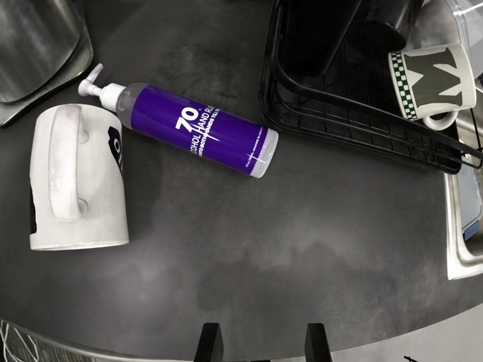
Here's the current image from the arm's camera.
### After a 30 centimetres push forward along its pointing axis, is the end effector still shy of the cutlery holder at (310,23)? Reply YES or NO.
NO

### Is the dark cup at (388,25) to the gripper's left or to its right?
Right

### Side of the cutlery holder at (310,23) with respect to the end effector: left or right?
Right

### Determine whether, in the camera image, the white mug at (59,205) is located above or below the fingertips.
Above

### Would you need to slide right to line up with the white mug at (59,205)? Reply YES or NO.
NO

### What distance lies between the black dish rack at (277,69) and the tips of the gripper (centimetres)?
15 centimetres

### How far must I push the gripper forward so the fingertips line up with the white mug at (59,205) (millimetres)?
24 millimetres

